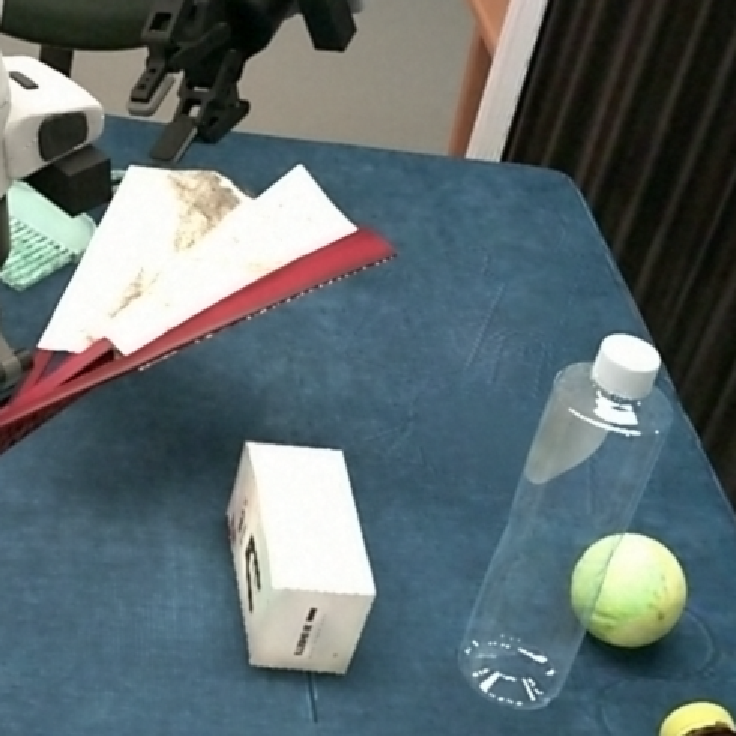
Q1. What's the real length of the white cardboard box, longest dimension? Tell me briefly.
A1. Roughly 14.1 centimeters at its longest.

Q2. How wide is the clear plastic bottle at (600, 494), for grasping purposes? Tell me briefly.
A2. 5.6 centimeters wide.

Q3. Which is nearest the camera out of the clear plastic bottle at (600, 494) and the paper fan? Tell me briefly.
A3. The clear plastic bottle is closest.

